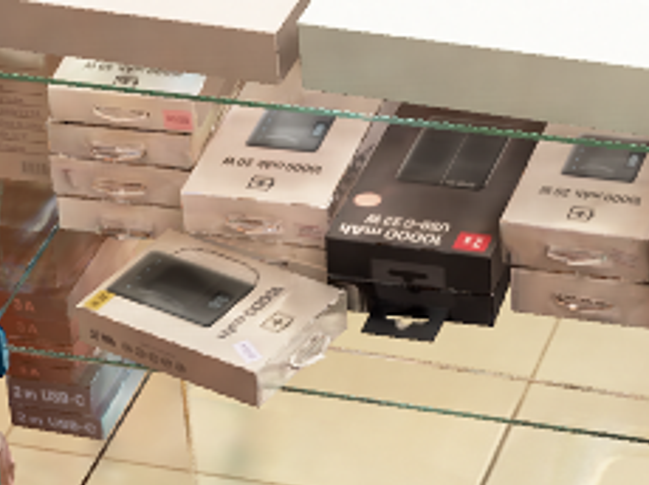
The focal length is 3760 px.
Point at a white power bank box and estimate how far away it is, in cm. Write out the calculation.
Pixel: (261, 334)
Endpoints: (107, 280), (324, 357)
Apparent size = √((324 - 107)² + (357 - 280)²) = 230 px
Physical size ≈ 14.5 cm
Distance from the camera = focal length × physical size / apparent size = 3760 × 14.5 / 230 = 237.0 cm
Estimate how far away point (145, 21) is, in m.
2.168
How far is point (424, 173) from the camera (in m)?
2.349
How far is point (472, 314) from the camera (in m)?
2.300
